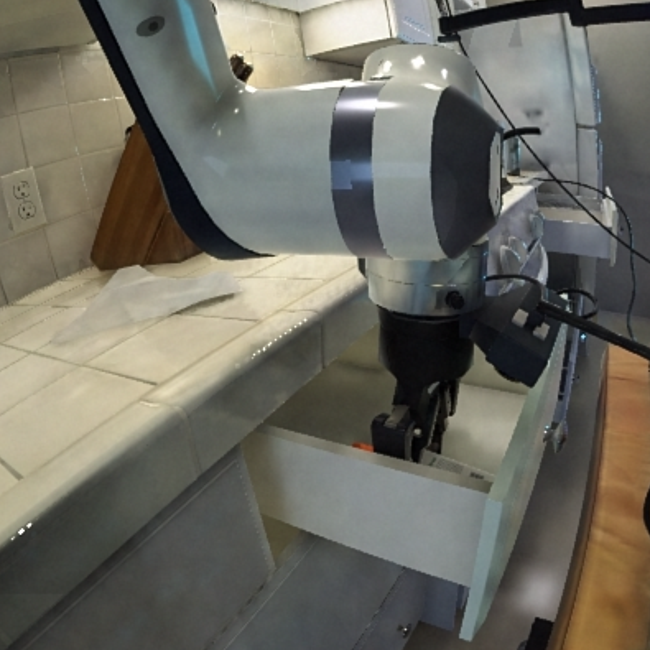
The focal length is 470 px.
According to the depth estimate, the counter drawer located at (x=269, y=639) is 0.365 m from the camera.
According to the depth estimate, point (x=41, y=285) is 0.737 m from the camera.
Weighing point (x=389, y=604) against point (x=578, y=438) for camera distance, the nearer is point (x=389, y=604).
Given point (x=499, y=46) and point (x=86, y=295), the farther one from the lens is point (x=499, y=46).
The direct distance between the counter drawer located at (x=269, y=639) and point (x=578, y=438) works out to 1.555 m.
